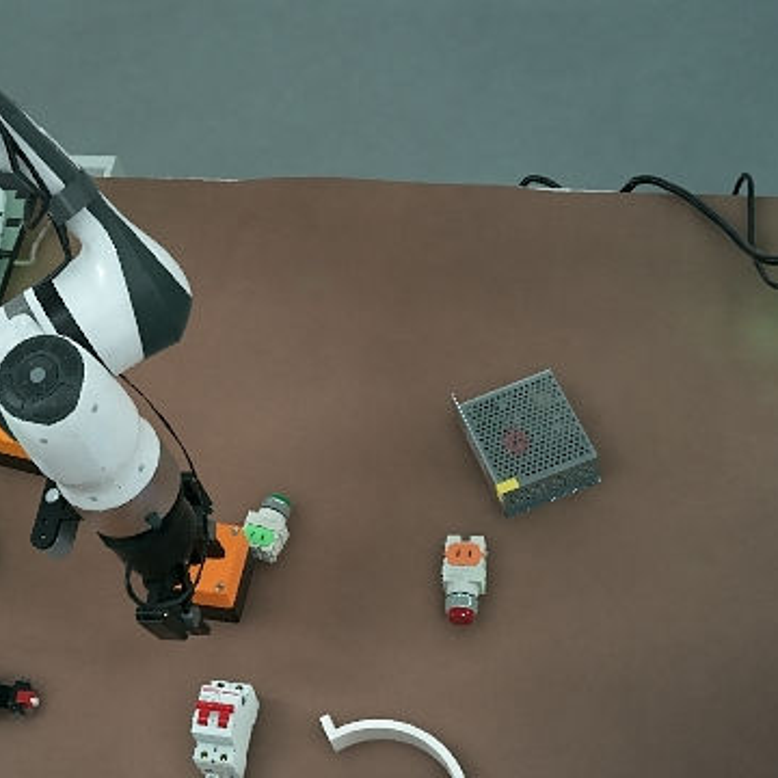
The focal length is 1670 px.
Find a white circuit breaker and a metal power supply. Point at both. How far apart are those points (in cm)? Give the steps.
White circuit breaker: pixel (217, 757), depth ~ 146.7 cm
Metal power supply: pixel (511, 448), depth ~ 157.5 cm
Gap across the image ~ 38.6 cm
Depth gap = 157.5 - 146.7 = 10.8 cm
Straight-line distance = sqrt(gap across the image**2 + depth gap**2) = sqrt(38.6**2 + 10.8**2) = 40.1 cm
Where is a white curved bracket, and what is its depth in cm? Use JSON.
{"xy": [394, 729], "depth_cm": 146.0}
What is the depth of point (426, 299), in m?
1.74
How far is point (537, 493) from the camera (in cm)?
156.9
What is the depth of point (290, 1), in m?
3.14
